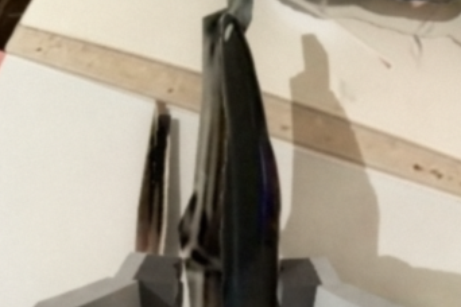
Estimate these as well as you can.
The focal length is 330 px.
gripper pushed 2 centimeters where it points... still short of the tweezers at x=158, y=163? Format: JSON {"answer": true}
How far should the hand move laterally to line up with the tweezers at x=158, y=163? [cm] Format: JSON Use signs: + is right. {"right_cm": -2.8}
